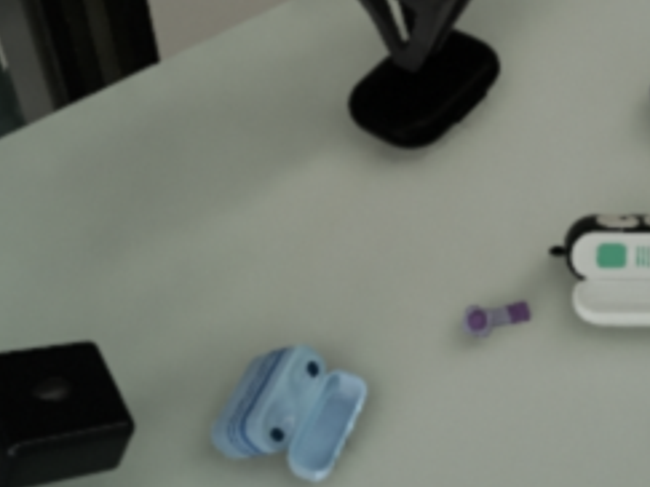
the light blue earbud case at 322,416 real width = 5.1 cm
